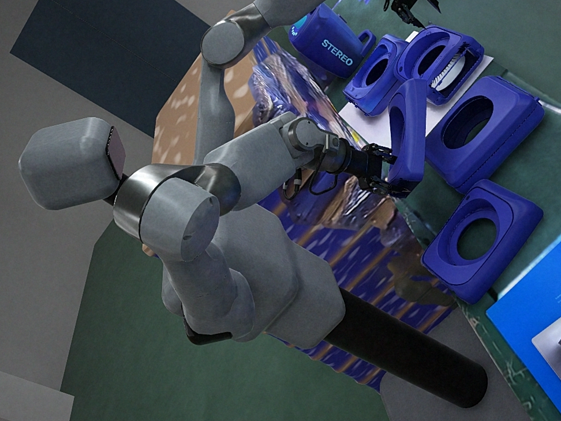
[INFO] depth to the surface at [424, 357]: 136 centimetres
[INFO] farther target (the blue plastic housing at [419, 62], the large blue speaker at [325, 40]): the large blue speaker
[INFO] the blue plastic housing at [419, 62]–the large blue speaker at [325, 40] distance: 45 centimetres
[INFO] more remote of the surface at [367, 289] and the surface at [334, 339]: the surface at [367, 289]
